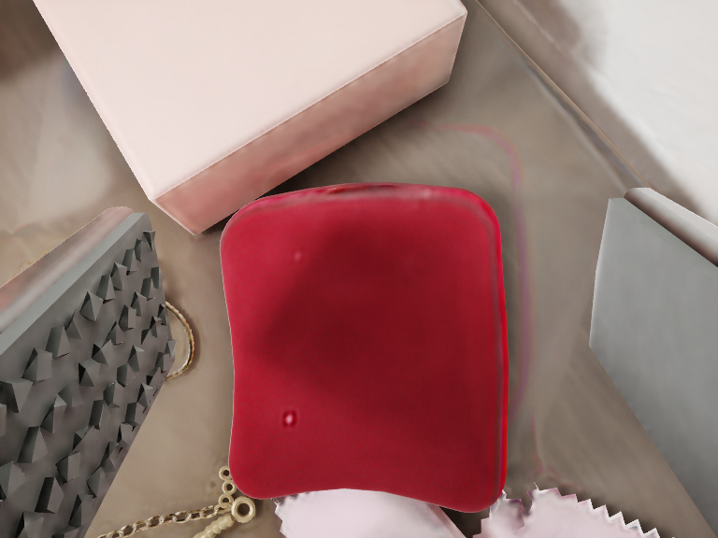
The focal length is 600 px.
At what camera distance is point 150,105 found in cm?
11.8

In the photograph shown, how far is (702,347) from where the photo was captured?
0.202 ft

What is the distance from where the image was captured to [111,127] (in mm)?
117

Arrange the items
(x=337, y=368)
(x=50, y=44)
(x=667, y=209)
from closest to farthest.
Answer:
(x=667, y=209) → (x=337, y=368) → (x=50, y=44)

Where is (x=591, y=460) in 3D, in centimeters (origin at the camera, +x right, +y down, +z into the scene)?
(5.2, 4.3, 13.4)

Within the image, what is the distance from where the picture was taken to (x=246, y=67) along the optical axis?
11.9 centimetres

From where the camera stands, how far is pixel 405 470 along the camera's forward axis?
4.13 inches

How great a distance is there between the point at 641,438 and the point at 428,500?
0.06 metres

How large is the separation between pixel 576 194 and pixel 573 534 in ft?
0.25

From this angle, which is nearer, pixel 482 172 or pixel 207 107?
pixel 207 107

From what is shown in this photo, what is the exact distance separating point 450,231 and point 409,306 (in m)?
0.02

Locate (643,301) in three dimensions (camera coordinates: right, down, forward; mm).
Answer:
(35, 4, 75)

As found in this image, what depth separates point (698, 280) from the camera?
0.06 metres

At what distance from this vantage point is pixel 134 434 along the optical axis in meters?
0.08

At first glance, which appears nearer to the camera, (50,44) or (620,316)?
(620,316)

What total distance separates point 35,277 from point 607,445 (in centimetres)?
12.1

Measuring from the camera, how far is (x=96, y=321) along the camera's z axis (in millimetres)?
68
